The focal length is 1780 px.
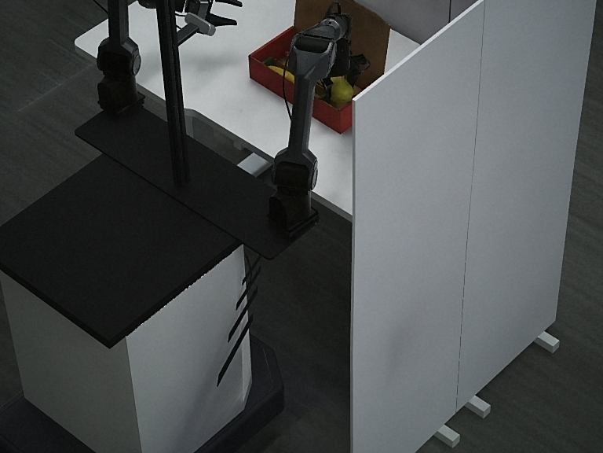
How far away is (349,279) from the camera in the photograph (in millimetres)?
5071

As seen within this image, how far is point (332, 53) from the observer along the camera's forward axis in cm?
399.7

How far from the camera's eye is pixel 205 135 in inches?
199.12

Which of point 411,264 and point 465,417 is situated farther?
point 465,417

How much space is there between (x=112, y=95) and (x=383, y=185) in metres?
0.92

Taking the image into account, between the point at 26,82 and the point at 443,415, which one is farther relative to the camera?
the point at 26,82

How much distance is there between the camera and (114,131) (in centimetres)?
439.7

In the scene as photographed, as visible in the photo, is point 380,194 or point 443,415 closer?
point 380,194

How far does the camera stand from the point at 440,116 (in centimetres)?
380.1

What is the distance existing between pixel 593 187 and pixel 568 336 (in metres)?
0.60

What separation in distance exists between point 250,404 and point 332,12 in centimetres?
104.2

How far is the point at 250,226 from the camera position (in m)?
4.16

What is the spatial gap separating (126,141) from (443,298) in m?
0.87

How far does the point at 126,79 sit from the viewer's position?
437.2 cm

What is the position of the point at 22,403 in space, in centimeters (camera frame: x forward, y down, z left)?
(459.2, 45.7, 72.0)

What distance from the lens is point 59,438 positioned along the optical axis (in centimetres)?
451.0

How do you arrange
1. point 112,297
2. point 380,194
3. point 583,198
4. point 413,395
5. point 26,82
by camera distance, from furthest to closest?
point 26,82, point 583,198, point 413,395, point 112,297, point 380,194

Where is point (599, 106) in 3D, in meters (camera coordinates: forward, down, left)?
(5.566, -0.374, -0.931)

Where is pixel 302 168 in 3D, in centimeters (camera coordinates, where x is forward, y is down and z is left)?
(403.5, -13.1, -0.3)

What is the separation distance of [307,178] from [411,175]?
30.0cm

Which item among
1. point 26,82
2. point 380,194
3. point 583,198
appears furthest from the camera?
point 26,82

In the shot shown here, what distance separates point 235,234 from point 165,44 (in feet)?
1.58

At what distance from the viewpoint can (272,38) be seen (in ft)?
14.91
